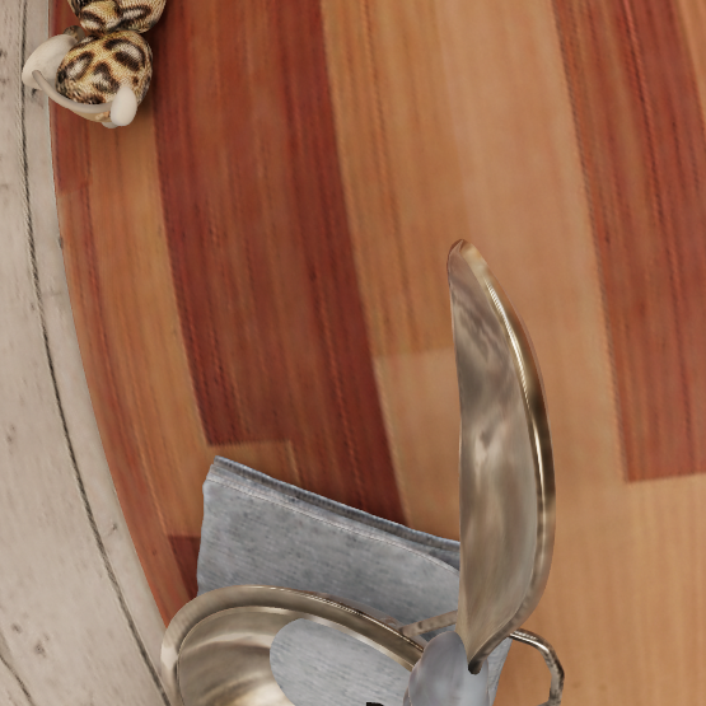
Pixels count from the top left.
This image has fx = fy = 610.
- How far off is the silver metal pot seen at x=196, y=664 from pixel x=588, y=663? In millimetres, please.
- Around 114 millimeters, point to point.
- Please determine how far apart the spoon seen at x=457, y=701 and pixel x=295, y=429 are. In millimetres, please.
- Approximately 107 millimeters.
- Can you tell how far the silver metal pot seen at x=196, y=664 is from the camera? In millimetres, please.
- It's 165 millimeters away.
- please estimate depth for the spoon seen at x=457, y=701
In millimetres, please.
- Around 67 millimeters.
